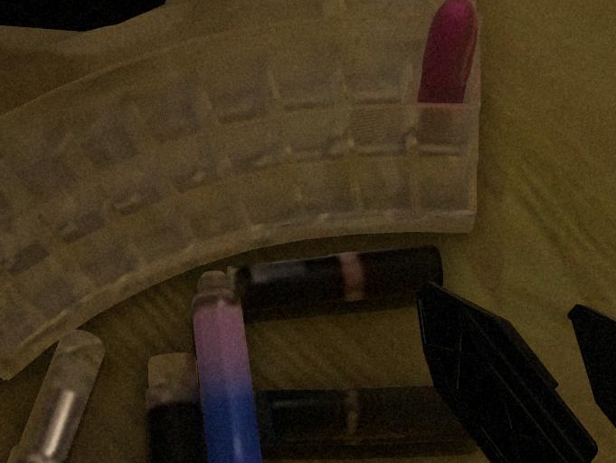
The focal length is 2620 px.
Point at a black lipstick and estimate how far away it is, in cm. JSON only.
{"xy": [312, 426], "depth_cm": 94.8}
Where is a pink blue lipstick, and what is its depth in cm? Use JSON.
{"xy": [232, 356], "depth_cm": 95.9}
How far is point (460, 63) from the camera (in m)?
1.003
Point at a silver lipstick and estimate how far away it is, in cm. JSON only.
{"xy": [52, 419], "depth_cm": 93.8}
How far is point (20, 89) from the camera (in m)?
1.025
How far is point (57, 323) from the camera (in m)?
0.962
